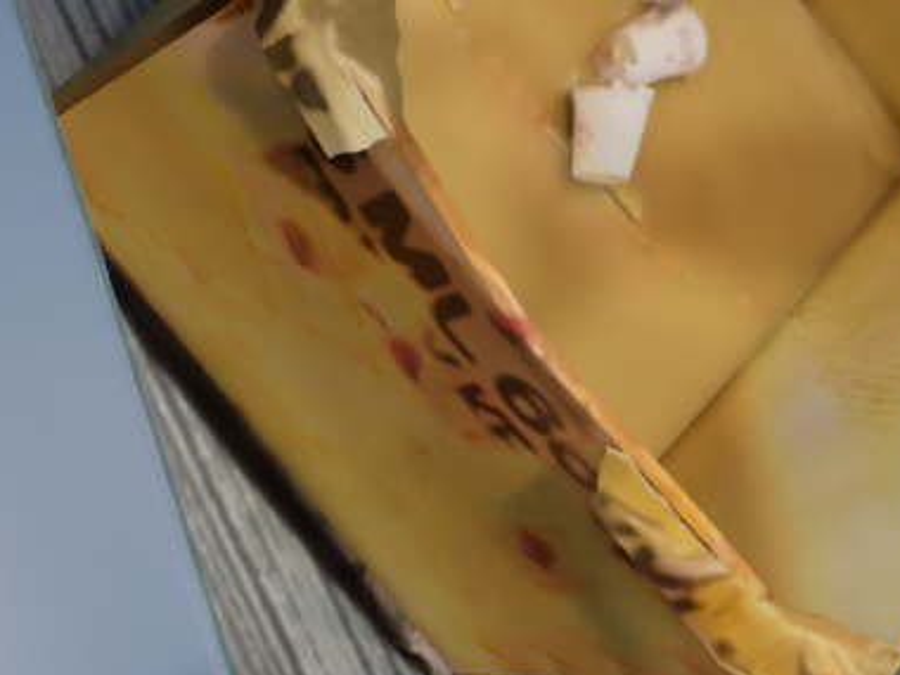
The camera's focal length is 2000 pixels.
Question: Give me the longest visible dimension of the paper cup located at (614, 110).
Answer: 0.07 m

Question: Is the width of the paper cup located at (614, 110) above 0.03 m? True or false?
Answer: True

